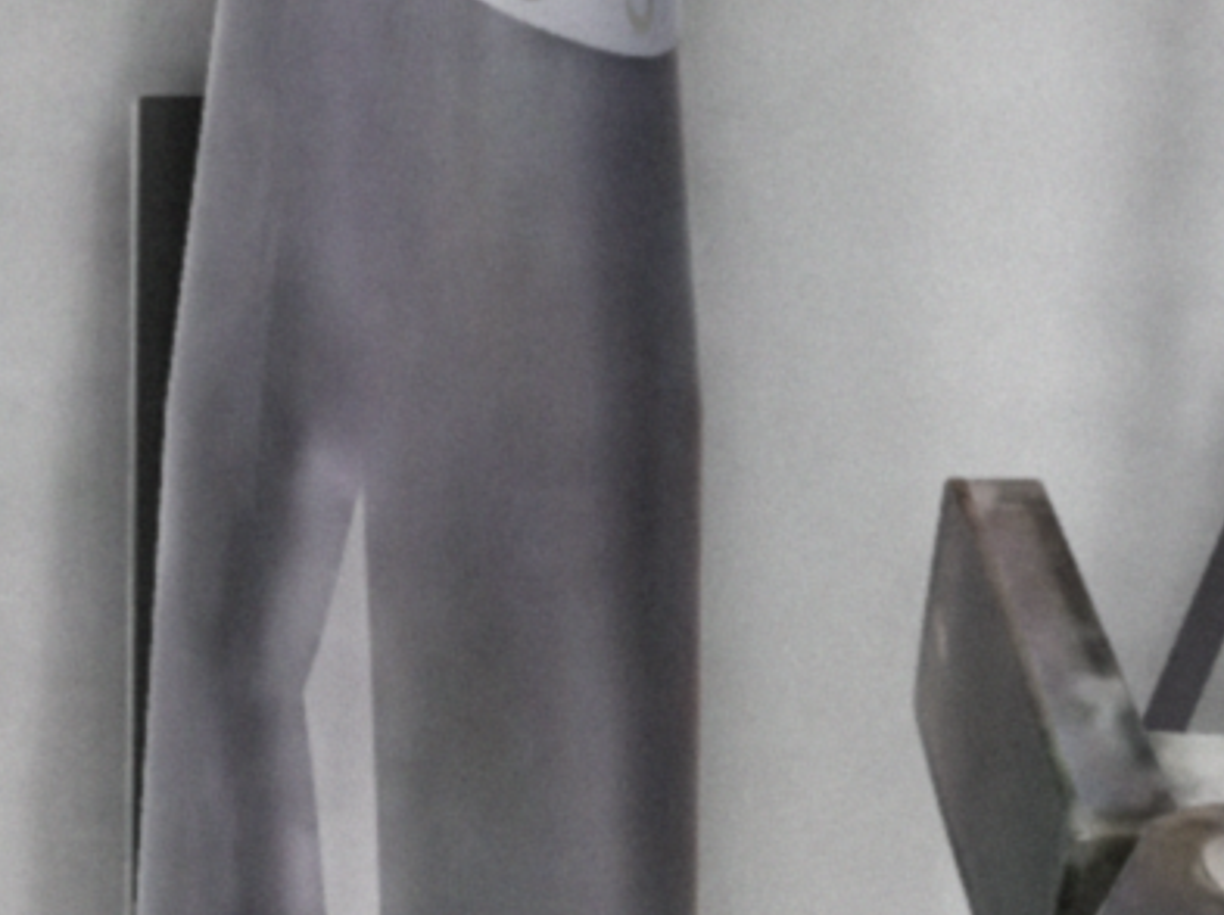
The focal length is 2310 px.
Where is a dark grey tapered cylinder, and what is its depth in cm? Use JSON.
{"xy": [359, 487], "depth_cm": 17.8}
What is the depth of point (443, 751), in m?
0.180
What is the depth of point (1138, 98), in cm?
22.1
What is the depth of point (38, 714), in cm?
22.4
